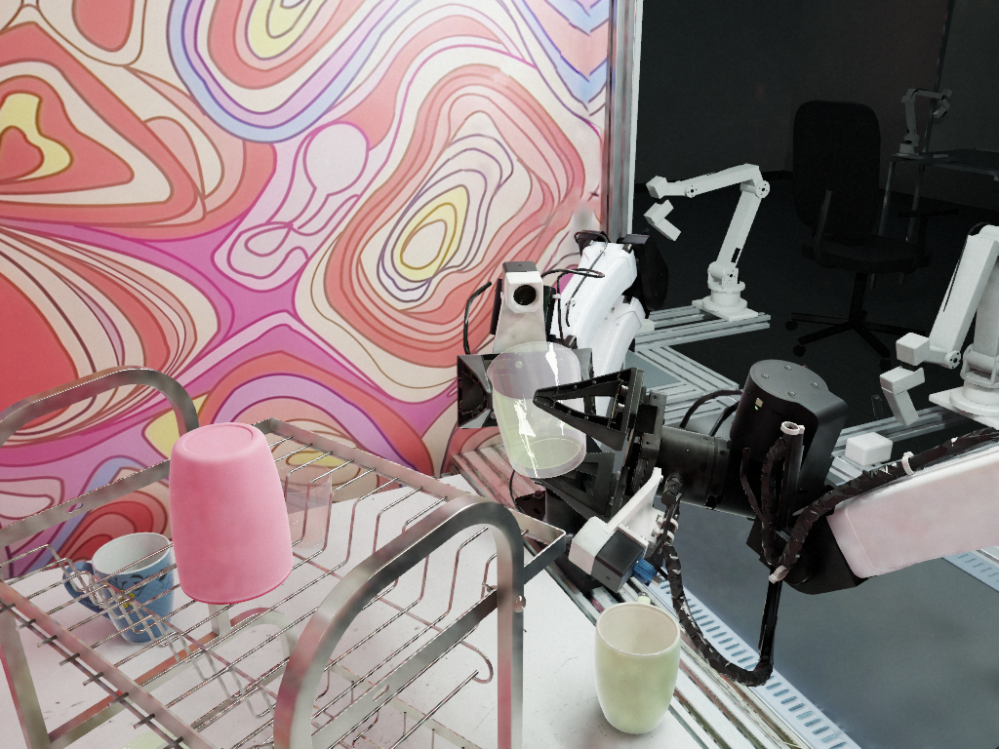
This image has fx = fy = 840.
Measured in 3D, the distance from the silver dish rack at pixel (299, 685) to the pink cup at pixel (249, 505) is 21.1 centimetres.
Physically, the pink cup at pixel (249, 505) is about 11.9 centimetres in length.
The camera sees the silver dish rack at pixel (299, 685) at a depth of 34.8 centimetres.
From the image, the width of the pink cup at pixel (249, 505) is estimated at 7.3 centimetres.
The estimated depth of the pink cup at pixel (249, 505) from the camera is 53.9 centimetres.
